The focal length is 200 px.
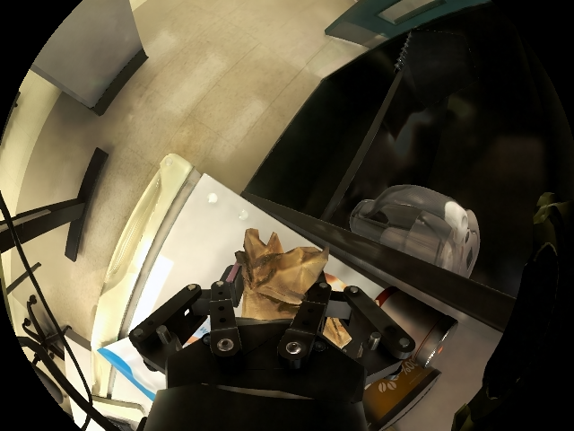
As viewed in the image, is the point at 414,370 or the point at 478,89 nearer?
the point at 414,370

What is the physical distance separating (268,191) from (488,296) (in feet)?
3.248

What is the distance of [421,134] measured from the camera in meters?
0.482

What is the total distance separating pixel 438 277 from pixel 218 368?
0.186 meters

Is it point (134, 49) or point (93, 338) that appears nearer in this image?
point (93, 338)

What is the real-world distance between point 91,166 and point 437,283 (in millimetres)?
1184

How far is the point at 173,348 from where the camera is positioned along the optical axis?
7.4cm

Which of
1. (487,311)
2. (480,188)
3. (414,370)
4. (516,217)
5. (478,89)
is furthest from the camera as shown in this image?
(478,89)

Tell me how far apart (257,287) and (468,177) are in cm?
61.0

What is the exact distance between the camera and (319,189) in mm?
1040

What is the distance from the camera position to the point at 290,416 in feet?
0.094

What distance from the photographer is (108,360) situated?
14.9 centimetres

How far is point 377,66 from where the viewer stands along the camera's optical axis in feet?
2.484

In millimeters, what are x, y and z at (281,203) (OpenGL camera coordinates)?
(-31, 64, -1073)

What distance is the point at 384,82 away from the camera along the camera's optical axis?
2.703ft

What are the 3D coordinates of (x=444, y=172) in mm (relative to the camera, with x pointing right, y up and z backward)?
(476, 129, -481)

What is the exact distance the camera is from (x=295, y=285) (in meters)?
0.117
